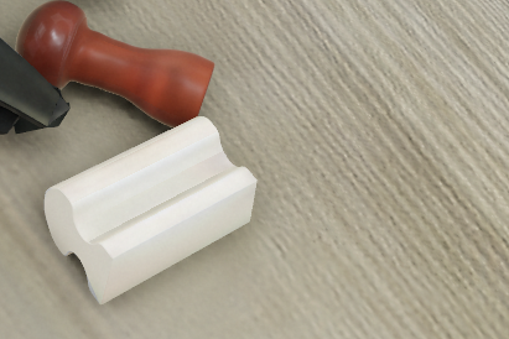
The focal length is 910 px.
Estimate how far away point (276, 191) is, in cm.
29.2
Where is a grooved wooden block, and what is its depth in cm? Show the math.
Pixel: (181, 186)
Opposite edges: (63, 253), (229, 160)
Span in the image = √((229 − 63)² + (253 − 160)²) = 190 px
Real span ≈ 5.4 cm
Depth = focal length × real span ÷ span in the image = 910 × 5.4 ÷ 190 = 25.9 cm
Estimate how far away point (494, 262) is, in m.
0.303
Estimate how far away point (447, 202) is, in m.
0.308
